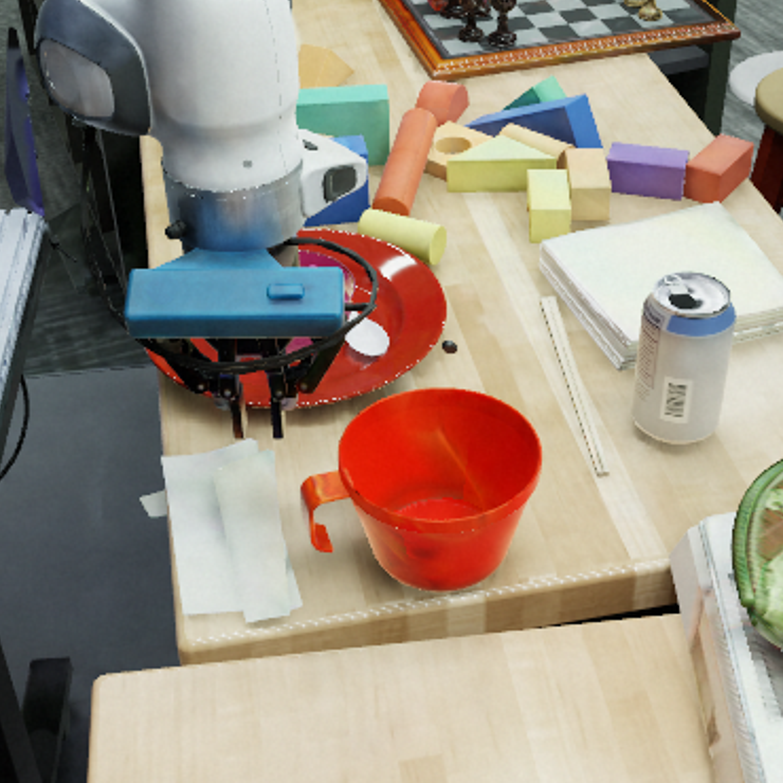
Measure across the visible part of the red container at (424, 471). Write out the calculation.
Real size: about 13.5 cm
Edges: (385, 571), (457, 388)
Size in pixels = sqrt((457 - 385)^2 + (571 - 388)^2) = 197 px
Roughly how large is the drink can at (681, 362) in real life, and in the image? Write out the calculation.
Real size: about 12.6 cm
Edges: (669, 441), (695, 273)
Size in pixels = sqrt((695 - 669)^2 + (441 - 273)^2) = 170 px
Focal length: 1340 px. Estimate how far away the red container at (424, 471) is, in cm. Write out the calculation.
Distance from the camera = focal length * real size / size in pixels = 1340 * 13.5 / 197 = 91.8 cm
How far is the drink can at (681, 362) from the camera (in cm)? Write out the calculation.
Distance from the camera = focal length * real size / size in pixels = 1340 * 12.6 / 170 = 99.3 cm
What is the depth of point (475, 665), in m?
0.844
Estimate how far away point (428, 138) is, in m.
1.333
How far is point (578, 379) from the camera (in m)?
1.065
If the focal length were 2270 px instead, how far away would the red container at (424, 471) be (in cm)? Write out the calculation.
Distance from the camera = focal length * real size / size in pixels = 2270 * 13.5 / 197 = 155.6 cm
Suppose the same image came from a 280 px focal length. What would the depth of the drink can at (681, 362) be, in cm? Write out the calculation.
Distance from the camera = focal length * real size / size in pixels = 280 * 12.6 / 170 = 20.8 cm
